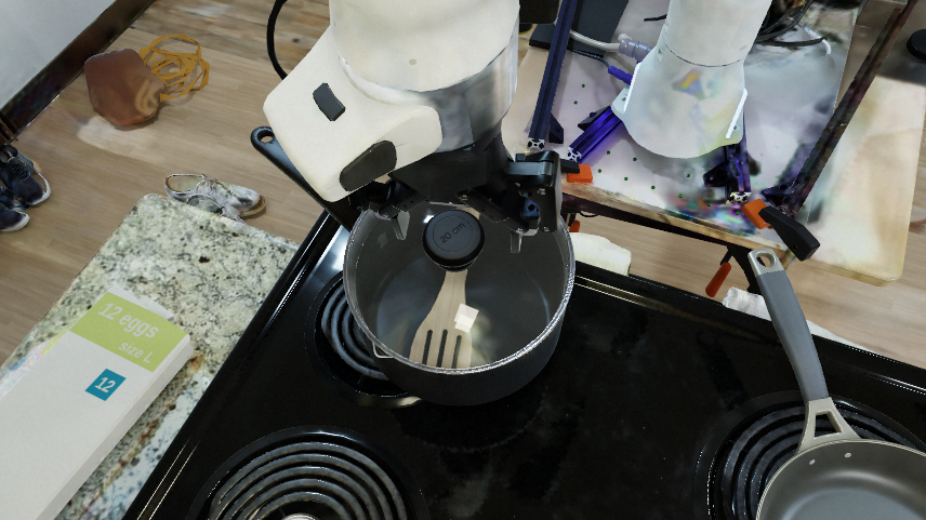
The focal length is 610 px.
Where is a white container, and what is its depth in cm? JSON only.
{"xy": [21, 453], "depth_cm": 59.6}
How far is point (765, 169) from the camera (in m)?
0.883
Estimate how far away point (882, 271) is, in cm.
80.6
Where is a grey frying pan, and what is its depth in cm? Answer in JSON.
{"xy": [865, 519], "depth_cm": 51.7}
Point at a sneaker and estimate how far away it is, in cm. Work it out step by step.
Location: (248, 201)
Edges: (164, 181), (264, 206)
Span in the image = sqrt((264 - 164)**2 + (206 - 181)**2) = 103 px
Real span ~ 31.8 cm
Depth = focal length * real span / span in the image = 610 * 31.8 / 103 = 188.3 cm
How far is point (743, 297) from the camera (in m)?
0.699
